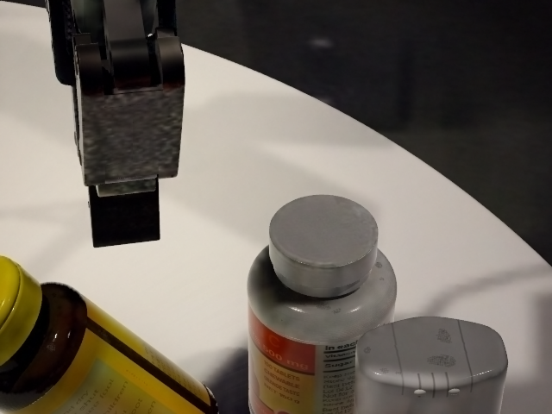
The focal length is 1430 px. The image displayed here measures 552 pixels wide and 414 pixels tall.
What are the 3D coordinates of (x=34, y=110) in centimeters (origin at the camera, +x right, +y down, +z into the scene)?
(-12.3, -4.9, 72.9)

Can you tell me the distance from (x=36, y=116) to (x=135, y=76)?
381 mm

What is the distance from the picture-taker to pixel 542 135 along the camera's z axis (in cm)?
234.8

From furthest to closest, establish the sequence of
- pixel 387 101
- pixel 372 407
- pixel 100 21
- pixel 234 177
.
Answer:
pixel 387 101 > pixel 234 177 > pixel 372 407 > pixel 100 21

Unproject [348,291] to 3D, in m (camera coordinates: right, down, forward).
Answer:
(0.026, 0.031, 0.513)

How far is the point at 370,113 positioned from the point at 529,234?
368 mm

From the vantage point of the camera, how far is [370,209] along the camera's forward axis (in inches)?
26.45

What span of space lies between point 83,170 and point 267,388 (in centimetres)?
17.6

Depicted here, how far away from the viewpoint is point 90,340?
1.606 ft

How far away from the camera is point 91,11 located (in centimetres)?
37.4

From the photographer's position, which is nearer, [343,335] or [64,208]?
[343,335]

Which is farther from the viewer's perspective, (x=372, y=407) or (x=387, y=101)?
(x=387, y=101)

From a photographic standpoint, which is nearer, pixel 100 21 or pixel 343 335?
pixel 100 21

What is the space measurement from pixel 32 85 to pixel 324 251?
0.953 feet

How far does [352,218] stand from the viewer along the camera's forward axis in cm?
52.0

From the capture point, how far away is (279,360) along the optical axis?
1.729ft

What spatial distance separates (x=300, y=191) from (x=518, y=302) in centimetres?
12.1

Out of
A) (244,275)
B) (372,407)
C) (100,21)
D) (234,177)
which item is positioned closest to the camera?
(100,21)

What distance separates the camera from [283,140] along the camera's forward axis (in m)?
0.711

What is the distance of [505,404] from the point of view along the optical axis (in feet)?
1.905

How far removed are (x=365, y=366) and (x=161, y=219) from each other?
24.7 cm

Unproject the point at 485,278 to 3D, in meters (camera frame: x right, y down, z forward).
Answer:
(0.093, 0.032, 0.637)

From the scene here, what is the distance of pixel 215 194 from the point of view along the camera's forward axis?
0.680m
